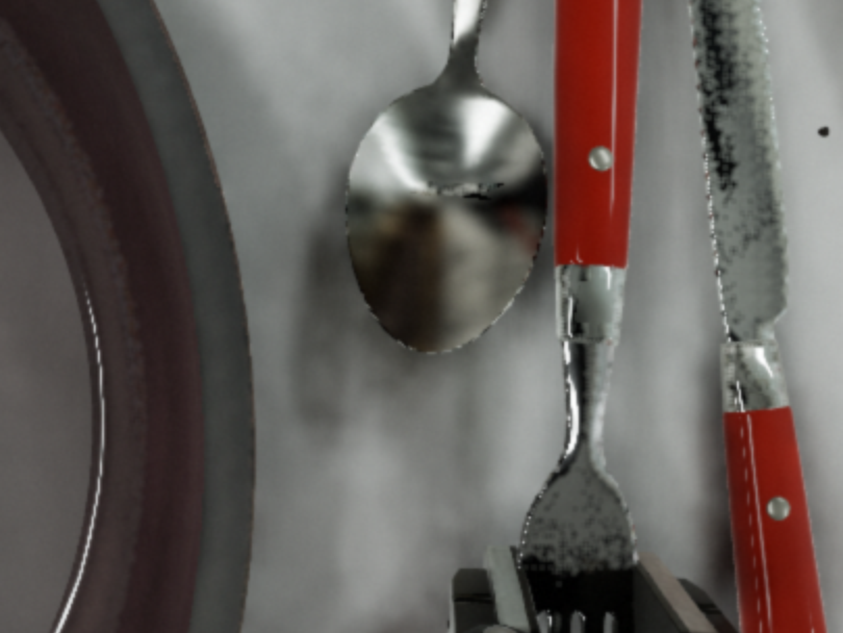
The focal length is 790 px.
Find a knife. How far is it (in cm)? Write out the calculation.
Location: (727, 44)
Endpoints: (718, 297), (788, 290)
Size in the image = sqrt((788 - 718)**2 + (297 - 290)**2) = 70 px
Real size ~ 1.5 cm
Depth = focal length * real size / size in the image = 790 * 1.5 / 70 = 16.9 cm
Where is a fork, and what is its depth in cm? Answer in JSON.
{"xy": [558, 546], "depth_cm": 14.8}
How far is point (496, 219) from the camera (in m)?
0.166
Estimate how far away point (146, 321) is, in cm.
16.3
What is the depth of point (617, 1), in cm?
15.5
